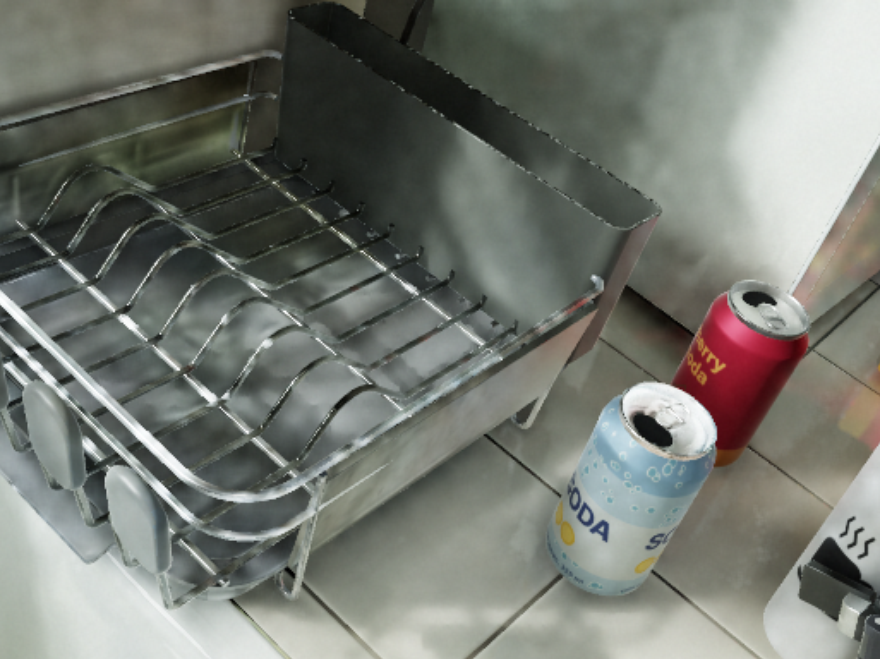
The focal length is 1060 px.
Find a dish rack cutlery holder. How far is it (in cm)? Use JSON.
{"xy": [453, 155], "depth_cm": 68.5}
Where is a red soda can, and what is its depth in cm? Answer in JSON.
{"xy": [750, 368], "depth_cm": 66.3}
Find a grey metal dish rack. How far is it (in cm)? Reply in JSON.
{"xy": [48, 170], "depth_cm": 66.1}
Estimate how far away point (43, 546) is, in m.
0.61
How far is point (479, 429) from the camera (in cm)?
62.9
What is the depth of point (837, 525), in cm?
54.4
